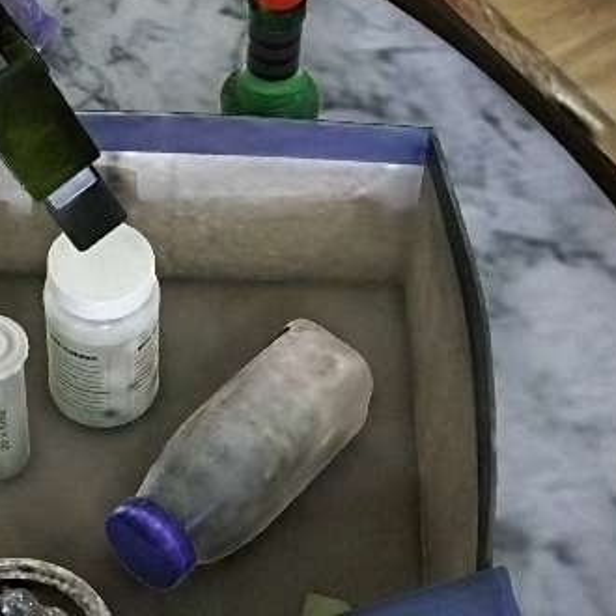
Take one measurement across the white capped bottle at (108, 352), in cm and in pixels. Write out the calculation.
Physical span ≈ 5.0 cm
Edges: (48, 356), (158, 350)
Span in the image = √((158 - 48)² + (356 - 350)²) = 110 px
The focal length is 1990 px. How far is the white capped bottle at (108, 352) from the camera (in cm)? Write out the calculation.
Depth = focal length · physical span / span in the image = 1990 · 5.0 / 110 = 90.5 cm
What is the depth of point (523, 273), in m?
1.005
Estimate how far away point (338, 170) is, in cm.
92.7
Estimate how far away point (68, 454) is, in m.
0.921
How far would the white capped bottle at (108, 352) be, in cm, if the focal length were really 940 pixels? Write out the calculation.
Depth = focal length · physical span / span in the image = 940 · 5.0 / 110 = 42.7 cm
